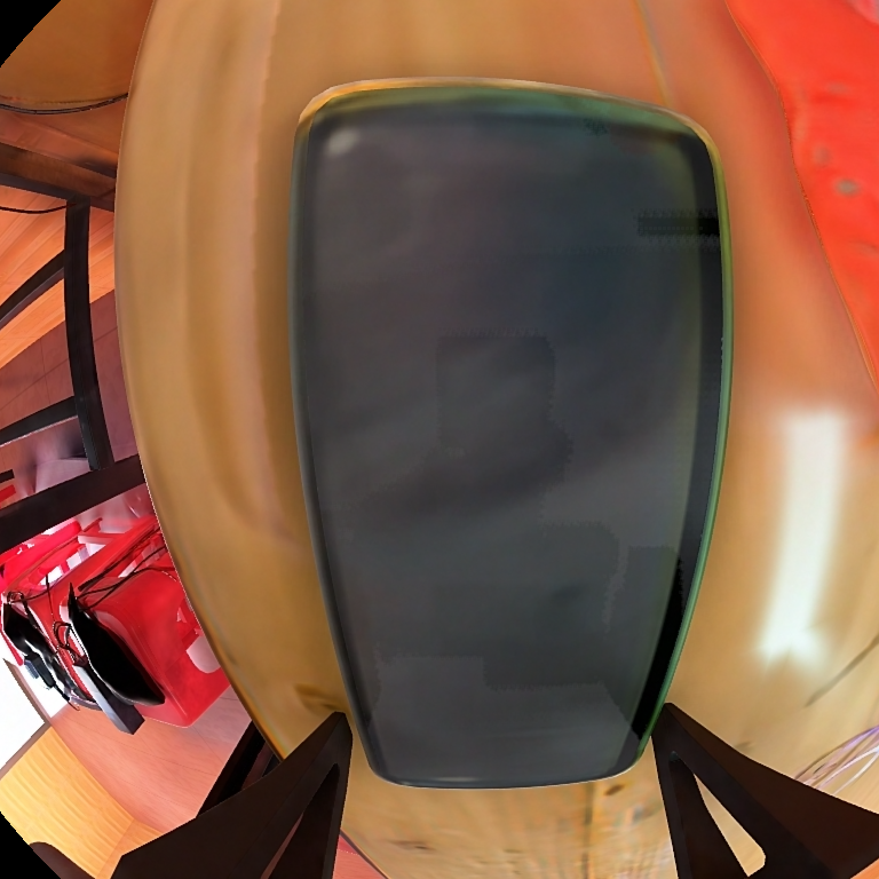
jaw alignment to point (214, 801)	27.6 centimetres to the left and 31.8 centimetres down
fingertip-to-point (234, 790) lateral offset	26.9 centimetres to the left
Image up/down needed from the gripper axis for point (234, 790)	Down
